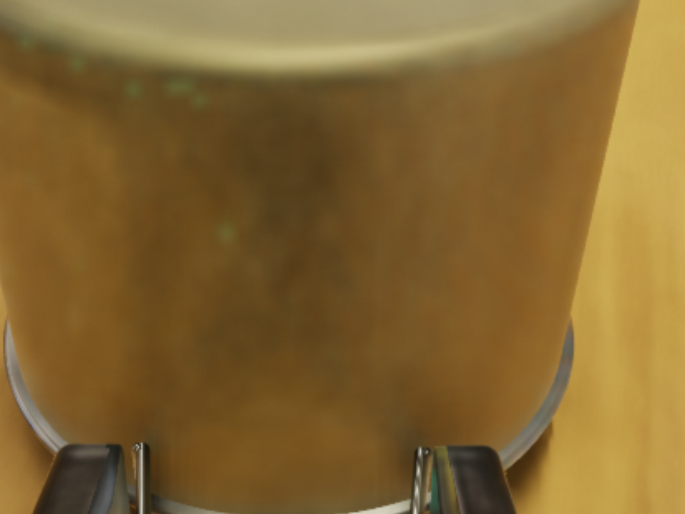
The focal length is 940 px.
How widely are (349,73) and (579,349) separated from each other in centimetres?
10.6

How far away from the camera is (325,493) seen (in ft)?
0.401

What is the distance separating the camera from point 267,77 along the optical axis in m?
0.087

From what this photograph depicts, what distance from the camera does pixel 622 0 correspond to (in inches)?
4.06

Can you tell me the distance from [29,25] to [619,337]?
5.02 inches

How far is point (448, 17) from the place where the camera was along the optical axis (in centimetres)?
9.4

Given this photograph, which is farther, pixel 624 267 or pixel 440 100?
pixel 624 267

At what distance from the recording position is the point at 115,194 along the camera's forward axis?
0.098 metres

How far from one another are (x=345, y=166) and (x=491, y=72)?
1.7cm

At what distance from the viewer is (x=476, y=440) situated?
128 millimetres

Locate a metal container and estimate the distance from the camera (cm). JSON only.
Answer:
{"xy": [374, 156], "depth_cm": 9.3}

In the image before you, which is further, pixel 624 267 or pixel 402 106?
pixel 624 267

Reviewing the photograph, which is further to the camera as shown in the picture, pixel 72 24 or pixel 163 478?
pixel 163 478

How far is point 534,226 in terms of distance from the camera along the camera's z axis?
4.35 inches

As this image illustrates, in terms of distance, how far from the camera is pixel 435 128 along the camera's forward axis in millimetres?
93

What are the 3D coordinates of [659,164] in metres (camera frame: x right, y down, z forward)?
(0.070, -0.020, 0.209)

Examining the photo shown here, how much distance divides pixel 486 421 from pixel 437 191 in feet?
0.139

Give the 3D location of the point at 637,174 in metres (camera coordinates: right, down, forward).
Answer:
(0.064, -0.018, 0.207)
